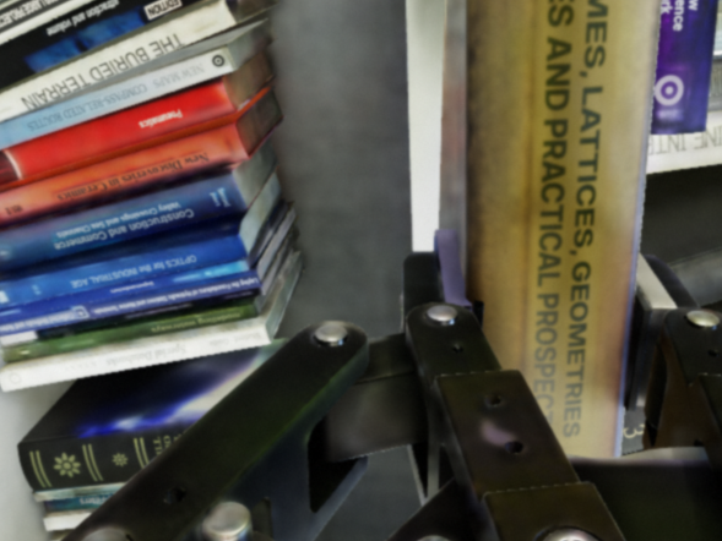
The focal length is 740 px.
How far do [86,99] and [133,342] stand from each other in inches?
8.02

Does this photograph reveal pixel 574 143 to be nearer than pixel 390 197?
Yes

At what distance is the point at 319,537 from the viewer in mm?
916

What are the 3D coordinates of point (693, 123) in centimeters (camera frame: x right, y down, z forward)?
(14.7, -6.5, 32.0)

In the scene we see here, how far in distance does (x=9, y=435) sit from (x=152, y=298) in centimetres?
19.3

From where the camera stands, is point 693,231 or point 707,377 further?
point 693,231

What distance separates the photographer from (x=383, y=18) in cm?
69.1

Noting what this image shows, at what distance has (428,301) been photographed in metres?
0.139

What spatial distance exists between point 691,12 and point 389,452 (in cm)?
65.2

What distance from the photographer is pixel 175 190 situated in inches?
23.11

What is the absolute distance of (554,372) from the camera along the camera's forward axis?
0.134 m

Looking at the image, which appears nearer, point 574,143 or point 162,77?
point 574,143

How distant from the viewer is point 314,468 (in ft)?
0.398

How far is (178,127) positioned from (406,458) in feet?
1.552

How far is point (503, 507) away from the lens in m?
0.074

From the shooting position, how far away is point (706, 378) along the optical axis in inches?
3.88

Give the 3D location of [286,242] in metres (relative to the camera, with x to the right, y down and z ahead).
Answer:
(-0.071, -0.026, 0.708)
